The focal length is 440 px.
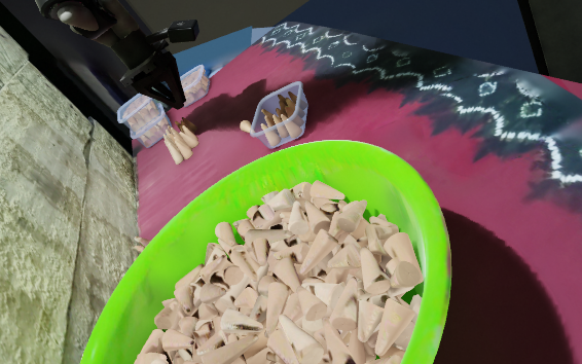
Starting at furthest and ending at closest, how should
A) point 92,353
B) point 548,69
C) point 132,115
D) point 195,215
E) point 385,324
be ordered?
1. point 132,115
2. point 548,69
3. point 195,215
4. point 92,353
5. point 385,324

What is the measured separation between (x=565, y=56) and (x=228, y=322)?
0.693 m

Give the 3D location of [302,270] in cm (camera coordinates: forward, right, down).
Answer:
(33.5, 0.8, 6.8)

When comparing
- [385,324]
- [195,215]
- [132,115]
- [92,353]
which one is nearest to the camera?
[385,324]

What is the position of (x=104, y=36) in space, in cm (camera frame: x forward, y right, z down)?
(65.2, -29.0, -22.3)

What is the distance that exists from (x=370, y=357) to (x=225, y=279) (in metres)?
0.131

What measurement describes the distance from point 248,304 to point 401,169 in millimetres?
154

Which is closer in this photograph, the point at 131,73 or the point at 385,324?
the point at 385,324

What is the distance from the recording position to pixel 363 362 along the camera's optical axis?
0.273 metres

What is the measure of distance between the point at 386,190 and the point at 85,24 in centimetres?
50.2

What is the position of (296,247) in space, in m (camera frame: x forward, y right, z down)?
(0.346, 0.003, 0.052)

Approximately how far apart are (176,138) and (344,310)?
0.563 m

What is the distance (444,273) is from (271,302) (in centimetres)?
13.5

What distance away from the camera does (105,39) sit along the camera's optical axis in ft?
2.153

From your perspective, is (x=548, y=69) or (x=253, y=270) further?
(x=548, y=69)

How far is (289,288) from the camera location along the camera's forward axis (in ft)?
1.071

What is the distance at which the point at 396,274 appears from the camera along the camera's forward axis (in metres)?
0.271

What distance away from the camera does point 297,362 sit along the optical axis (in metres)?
0.283

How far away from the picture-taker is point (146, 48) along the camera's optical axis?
2.218ft

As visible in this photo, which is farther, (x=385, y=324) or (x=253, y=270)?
(x=253, y=270)

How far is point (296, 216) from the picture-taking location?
35.8 centimetres

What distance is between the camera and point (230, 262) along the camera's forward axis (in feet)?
1.280

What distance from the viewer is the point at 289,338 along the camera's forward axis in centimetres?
28.5
